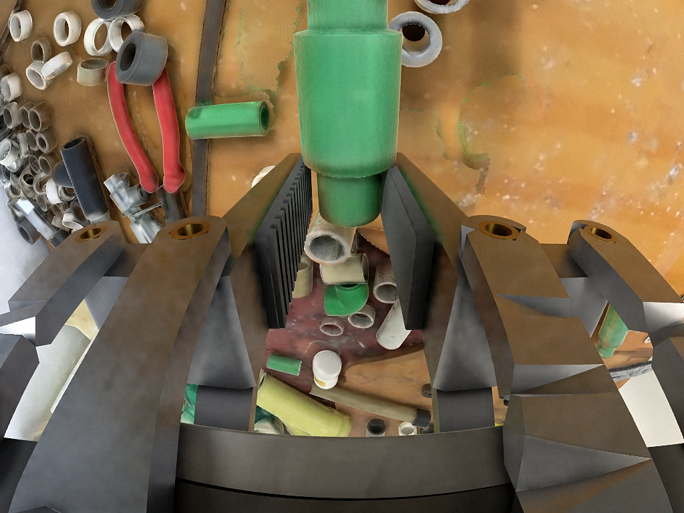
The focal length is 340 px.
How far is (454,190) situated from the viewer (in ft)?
0.66

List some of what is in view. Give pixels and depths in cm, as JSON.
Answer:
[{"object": "grey fitting", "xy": [139, 50], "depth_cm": 14.3}, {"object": "long beige pipe", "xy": [339, 397], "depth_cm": 41.1}, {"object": "white pipe ring", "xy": [47, 69], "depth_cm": 15.4}, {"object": "green short pipe", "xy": [238, 125], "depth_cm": 17.8}, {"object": "green coupling", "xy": [344, 113], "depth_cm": 7.5}, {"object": "silver-grey fitting", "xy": [118, 190], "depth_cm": 23.1}]

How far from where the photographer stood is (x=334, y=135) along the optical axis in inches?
3.11

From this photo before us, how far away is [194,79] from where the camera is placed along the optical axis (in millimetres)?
180

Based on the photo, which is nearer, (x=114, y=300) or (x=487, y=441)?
(x=487, y=441)

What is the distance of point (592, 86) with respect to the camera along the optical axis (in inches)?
5.33

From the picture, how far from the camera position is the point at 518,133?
16.7 cm

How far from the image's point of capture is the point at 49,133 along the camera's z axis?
8.54 inches

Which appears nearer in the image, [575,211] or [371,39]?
[371,39]

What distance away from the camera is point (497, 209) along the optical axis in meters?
0.20

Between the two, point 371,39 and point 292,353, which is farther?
point 292,353

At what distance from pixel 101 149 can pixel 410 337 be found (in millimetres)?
347

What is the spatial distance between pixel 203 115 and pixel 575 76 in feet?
0.71

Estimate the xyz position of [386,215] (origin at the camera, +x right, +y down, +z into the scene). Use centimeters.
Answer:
(1.3, -1.2, 9.6)

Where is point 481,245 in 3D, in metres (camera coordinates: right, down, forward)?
(0.017, -0.001, 0.038)

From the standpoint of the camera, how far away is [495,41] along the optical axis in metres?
0.14

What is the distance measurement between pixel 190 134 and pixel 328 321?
222 millimetres

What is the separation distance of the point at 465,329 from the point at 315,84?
2.46 inches
